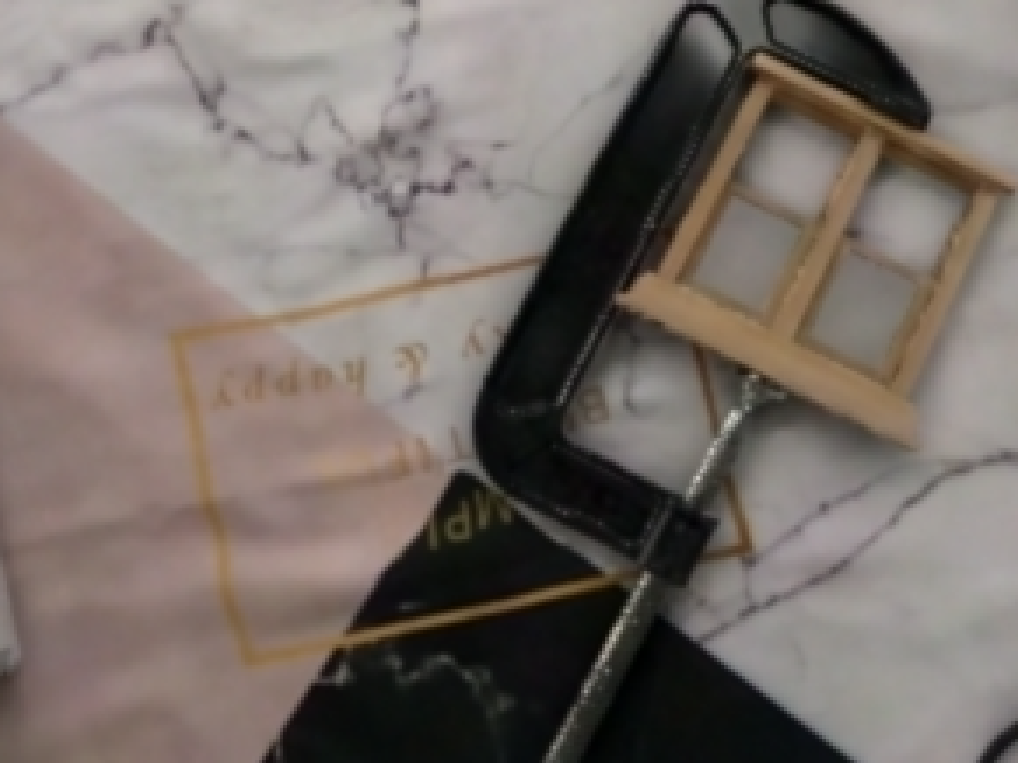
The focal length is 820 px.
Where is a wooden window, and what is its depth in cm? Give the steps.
Location: (837, 334)
Endpoints: (766, 379), (896, 119)
Apparent size = √((896 - 766)² + (379 - 119)²) = 291 px
Real size ≈ 14.5 cm
Depth = focal length × real size / apparent size = 820 × 14.5 / 291 = 40.9 cm
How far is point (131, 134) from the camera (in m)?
0.43
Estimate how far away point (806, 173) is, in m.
0.43
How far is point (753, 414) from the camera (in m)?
0.42
